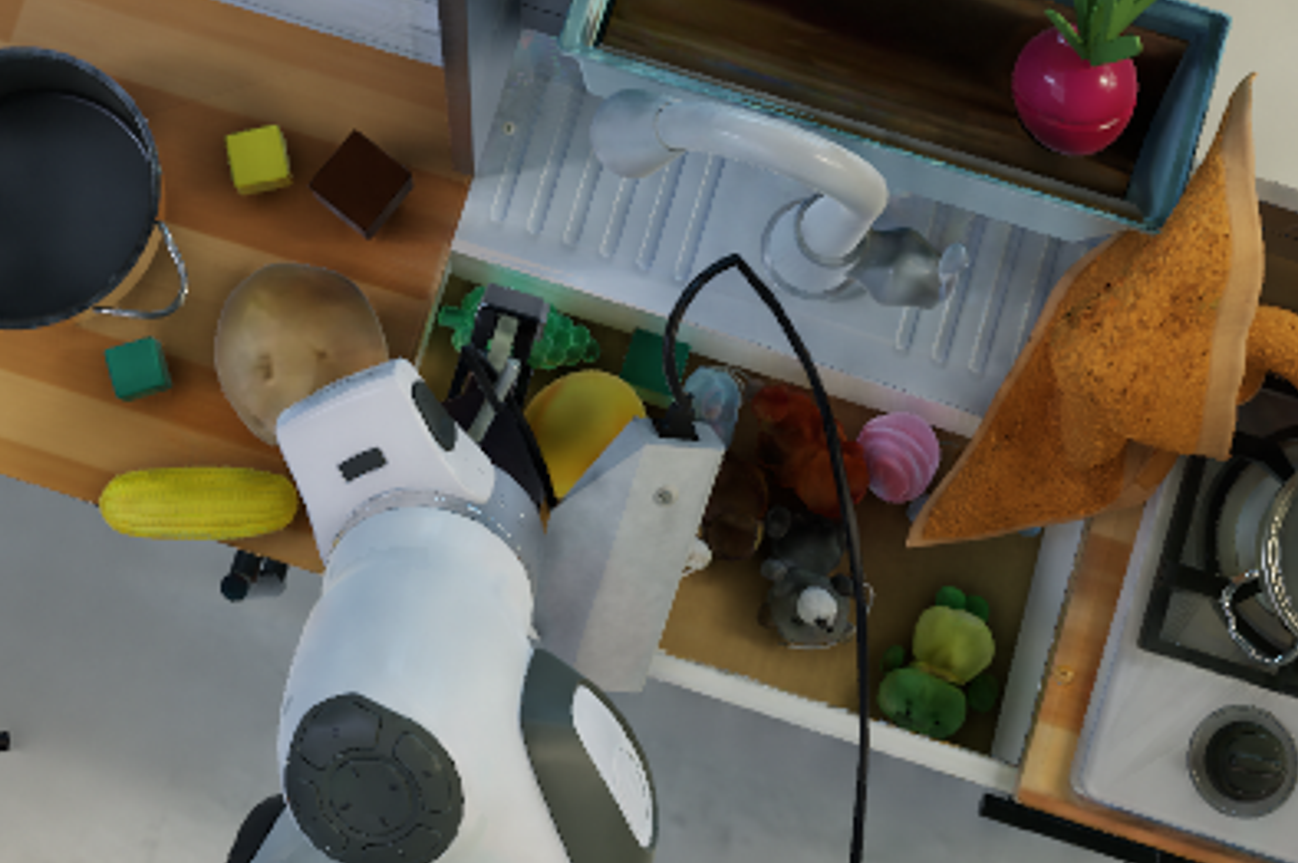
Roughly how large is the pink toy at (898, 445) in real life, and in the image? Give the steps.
Actual size ≈ 4.2 cm
Edge pixels: (890, 415), (912, 496)
Size in pixels = √((912 - 890)² + (496 - 415)²) = 84 px
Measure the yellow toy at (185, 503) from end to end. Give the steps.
Actual size ≈ 9.0 cm
Edge pixels: (98, 503), (295, 503)
Size in pixels = 295 - 98 = 197 px
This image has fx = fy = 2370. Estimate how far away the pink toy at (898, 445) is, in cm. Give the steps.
Distance = focal length × actual size / size in pixels = 2370 × 4.2 / 84 = 118.5 cm
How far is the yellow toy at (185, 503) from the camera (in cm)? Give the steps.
Distance = focal length × actual size / size in pixels = 2370 × 9.0 / 197 = 108.3 cm
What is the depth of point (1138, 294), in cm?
94.0
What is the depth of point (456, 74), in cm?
95.5
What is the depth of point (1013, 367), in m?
1.087
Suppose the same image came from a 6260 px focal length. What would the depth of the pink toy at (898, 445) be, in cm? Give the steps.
Distance = focal length × actual size / size in pixels = 6260 × 4.2 / 84 = 313.0 cm
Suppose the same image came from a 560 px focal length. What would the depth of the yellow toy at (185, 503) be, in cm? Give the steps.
Distance = focal length × actual size / size in pixels = 560 × 9.0 / 197 = 25.6 cm
